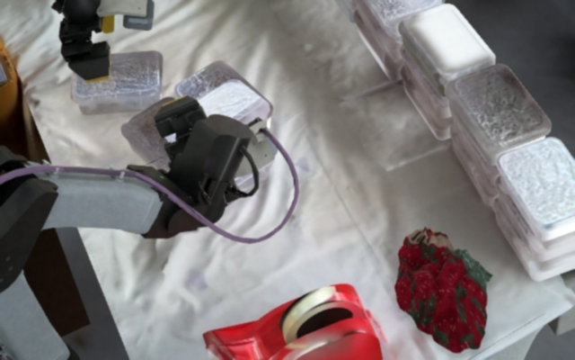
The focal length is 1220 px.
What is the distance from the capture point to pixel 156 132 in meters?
1.690

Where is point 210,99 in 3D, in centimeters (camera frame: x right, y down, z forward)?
(-10.5, -11.0, 165.8)

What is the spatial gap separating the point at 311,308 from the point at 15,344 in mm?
356

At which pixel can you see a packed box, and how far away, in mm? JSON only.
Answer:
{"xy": [484, 110], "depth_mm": 1610}

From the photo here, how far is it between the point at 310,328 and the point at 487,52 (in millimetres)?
469

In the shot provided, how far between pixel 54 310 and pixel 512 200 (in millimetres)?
1108

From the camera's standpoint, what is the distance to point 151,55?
1.852m

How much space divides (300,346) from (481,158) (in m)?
0.361

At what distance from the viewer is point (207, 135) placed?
138.4cm

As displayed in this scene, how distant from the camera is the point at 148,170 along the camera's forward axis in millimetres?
1389

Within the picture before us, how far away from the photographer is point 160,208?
1347 millimetres

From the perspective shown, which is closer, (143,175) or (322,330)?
(143,175)

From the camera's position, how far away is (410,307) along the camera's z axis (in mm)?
1565

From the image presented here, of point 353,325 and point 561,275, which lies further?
point 561,275

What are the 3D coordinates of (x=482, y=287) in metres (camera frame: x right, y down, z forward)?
(0.253, 0.139, 1.575)

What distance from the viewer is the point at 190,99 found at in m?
1.539

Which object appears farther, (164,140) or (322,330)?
(164,140)

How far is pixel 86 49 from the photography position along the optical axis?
5.568ft
